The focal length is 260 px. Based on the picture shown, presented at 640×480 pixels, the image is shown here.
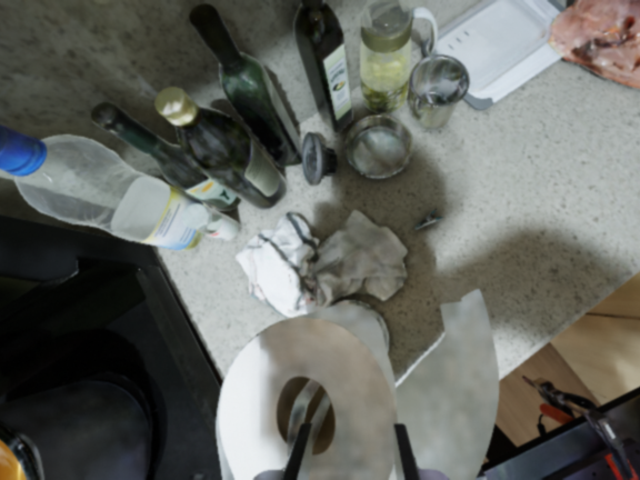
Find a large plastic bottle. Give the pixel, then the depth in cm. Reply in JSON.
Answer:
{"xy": [140, 213], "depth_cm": 42.1}

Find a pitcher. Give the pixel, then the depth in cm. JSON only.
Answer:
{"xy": [391, 85], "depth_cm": 43.8}

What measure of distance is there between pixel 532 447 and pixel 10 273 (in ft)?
2.387

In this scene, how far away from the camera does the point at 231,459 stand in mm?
181

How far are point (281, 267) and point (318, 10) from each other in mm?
358

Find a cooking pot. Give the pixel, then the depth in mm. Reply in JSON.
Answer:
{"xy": [81, 418], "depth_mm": 380}

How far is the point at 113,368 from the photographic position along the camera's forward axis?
0.490 metres

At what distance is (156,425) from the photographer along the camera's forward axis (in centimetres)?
47.9

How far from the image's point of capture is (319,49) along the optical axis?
0.354m

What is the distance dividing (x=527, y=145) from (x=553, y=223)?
163 millimetres

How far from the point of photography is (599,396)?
2.752 ft

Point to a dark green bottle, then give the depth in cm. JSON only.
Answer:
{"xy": [279, 138], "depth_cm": 44.8}

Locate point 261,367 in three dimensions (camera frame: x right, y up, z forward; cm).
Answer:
(-3.6, -8.7, 18.5)

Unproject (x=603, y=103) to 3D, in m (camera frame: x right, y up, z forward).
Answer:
(0.571, 0.273, 0.420)

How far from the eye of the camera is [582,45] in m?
0.418

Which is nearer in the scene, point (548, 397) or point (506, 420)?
point (548, 397)

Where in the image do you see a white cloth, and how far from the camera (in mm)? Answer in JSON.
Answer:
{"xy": [299, 288], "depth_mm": 443}

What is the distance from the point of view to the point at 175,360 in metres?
0.464

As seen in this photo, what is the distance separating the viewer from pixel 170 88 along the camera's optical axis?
306 millimetres

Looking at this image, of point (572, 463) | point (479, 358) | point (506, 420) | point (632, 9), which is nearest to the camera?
point (479, 358)

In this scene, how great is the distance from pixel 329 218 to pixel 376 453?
387 millimetres

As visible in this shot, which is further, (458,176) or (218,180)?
(458,176)
